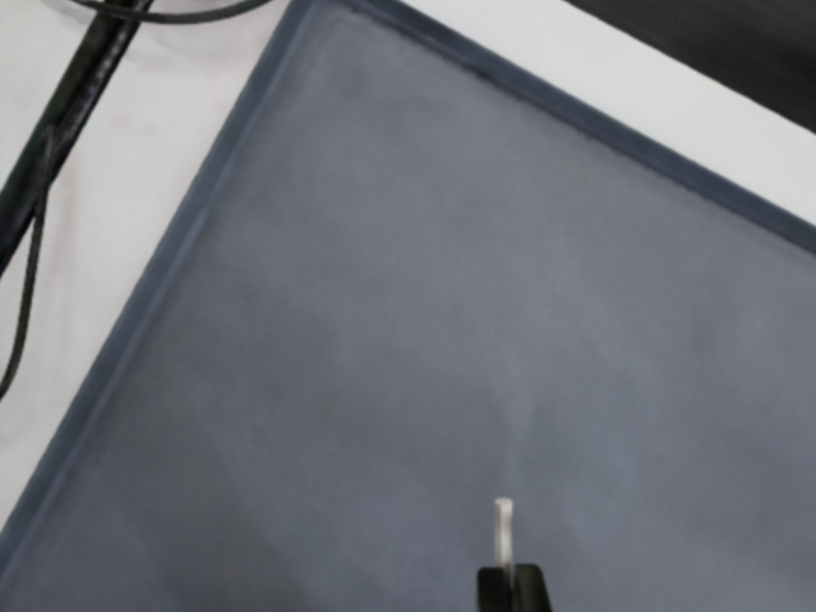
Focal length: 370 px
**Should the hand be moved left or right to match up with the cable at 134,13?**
left

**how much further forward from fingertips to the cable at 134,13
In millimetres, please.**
280

